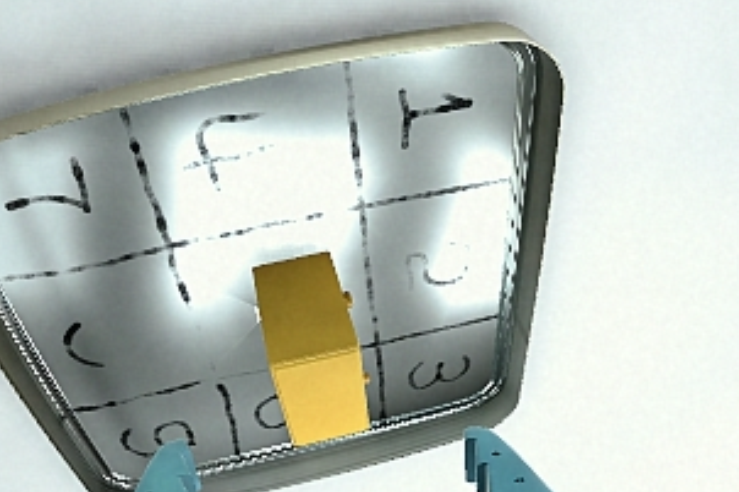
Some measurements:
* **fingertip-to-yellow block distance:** 34 millimetres.
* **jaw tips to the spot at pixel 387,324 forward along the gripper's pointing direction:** 85 millimetres.
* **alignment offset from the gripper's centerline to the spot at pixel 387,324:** 7 millimetres to the left, 13 millimetres down.
